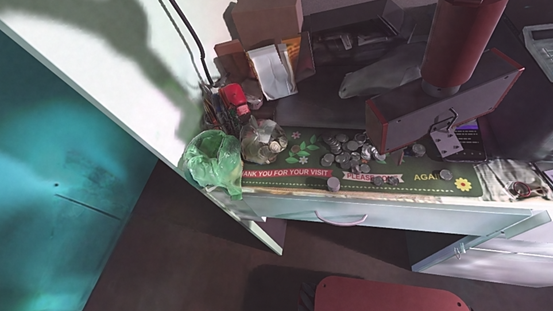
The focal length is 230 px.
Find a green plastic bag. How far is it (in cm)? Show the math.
Pixel: (223, 164)
Edge pixels: (211, 129), (212, 189)
Apparent span = √((212 - 211)² + (189 - 129)²) = 60 px
True span ≈ 13.1 cm
Depth = focal length × true span / apparent span = 230 × 13.1 / 60 = 50.2 cm
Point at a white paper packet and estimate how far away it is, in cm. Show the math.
Pixel: (274, 84)
Edge pixels: (257, 79), (292, 70)
Apparent span = √((292 - 257)² + (79 - 70)²) = 36 px
True span ≈ 9.1 cm
Depth = focal length × true span / apparent span = 230 × 9.1 / 36 = 58.1 cm
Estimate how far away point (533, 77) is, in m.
0.381
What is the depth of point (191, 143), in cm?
49.0
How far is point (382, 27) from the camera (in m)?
0.589
